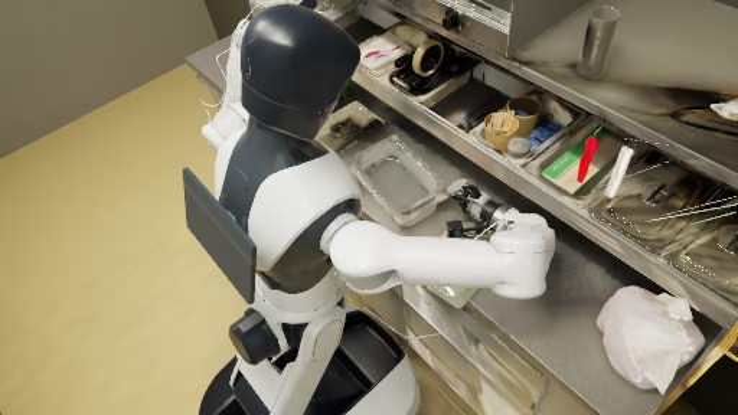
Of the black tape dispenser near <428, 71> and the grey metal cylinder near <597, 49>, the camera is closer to the grey metal cylinder.
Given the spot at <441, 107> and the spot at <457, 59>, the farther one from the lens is the spot at <441, 107>.
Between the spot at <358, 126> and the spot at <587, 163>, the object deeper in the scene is the spot at <358, 126>.
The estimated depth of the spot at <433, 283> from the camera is 37.1 inches.
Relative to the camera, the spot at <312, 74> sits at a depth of 33.9 inches.
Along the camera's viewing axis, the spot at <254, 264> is 38.0 inches out.
